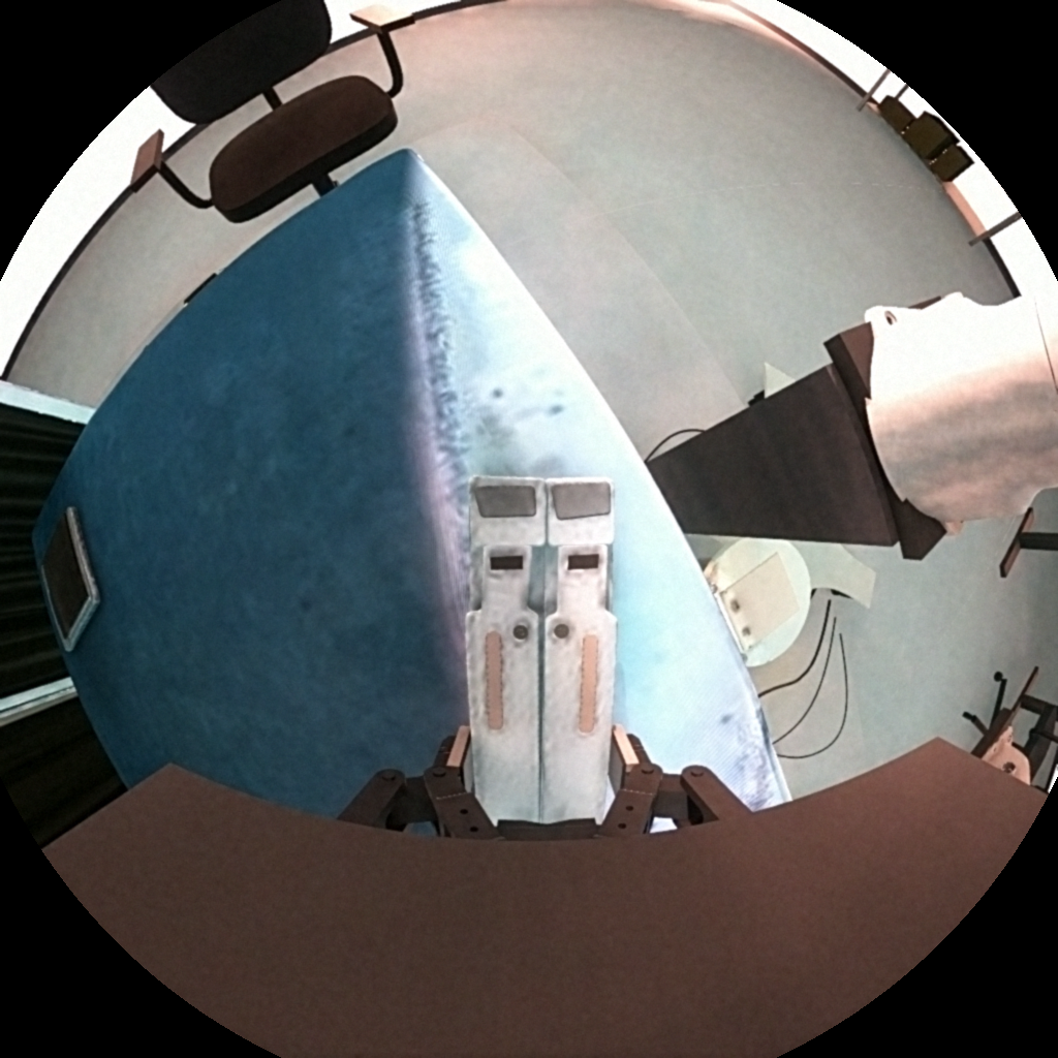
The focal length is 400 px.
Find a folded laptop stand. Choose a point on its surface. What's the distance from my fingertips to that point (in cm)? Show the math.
Where the fingertips would meet: pixel (540, 745), depth ≈ 17.0 cm
Folded laptop stand: pixel (566, 598), depth ≈ 15.7 cm
Ahead = object depth - fingertip depth = 15.7 - 17.0 = -1.3 cm
Right of the fingertips ≈ 0.9 cm
Down from the fingertips ≈ -7.4 cm
Straight-line distance = √(ahead² + right² + down²) = √((-1.3)² + 0.9² + (-7.4)²) = 7.6 cm
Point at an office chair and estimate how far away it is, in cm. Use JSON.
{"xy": [333, 138], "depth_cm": 49.1}
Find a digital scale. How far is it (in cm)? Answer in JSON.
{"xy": [73, 561], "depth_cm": 19.4}
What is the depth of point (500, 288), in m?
0.207
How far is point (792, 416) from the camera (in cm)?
27.0
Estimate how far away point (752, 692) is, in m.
0.210
